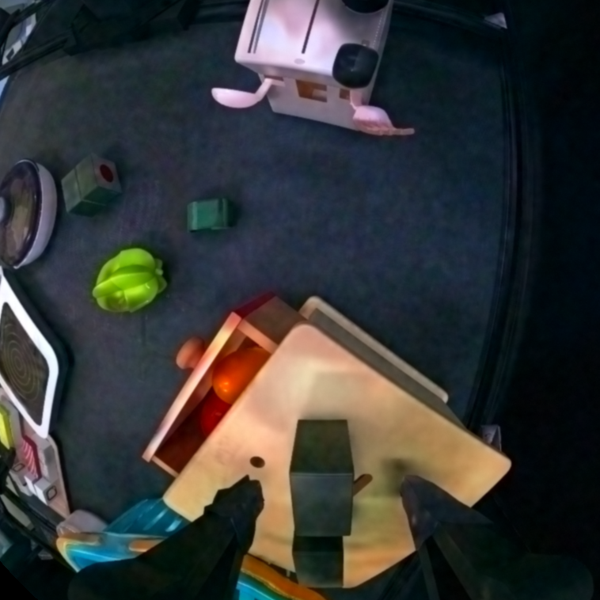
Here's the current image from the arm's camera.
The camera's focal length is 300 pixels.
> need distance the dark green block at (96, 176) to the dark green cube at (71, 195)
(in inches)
~1.3 inches
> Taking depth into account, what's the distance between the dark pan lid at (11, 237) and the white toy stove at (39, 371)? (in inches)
~5.7 inches
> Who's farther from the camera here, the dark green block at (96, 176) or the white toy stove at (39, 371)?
the white toy stove
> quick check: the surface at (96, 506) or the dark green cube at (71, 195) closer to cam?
the dark green cube at (71, 195)
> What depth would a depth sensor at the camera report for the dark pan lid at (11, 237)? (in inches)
~8.2 inches
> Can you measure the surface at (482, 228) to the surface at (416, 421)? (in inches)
~7.0 inches
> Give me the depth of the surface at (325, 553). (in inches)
~3.6 inches
